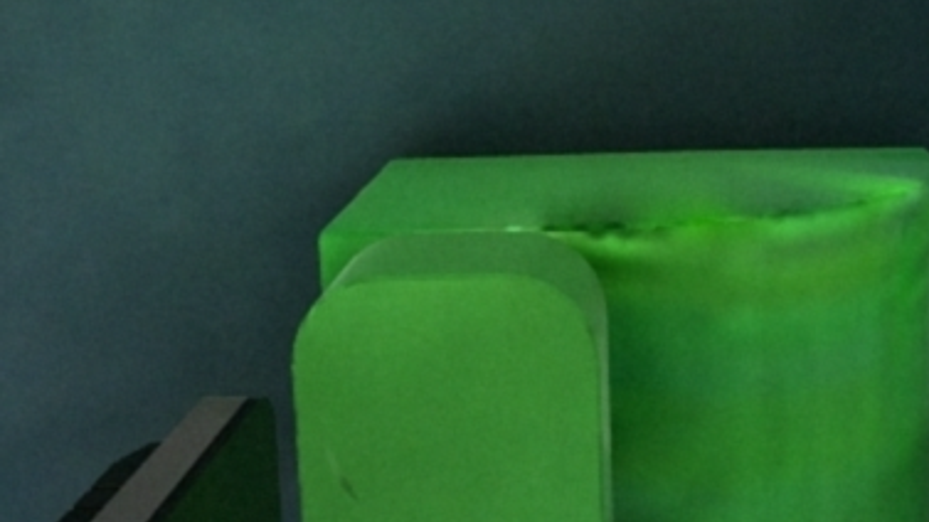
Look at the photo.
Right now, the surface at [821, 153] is 40 mm from the gripper tips.
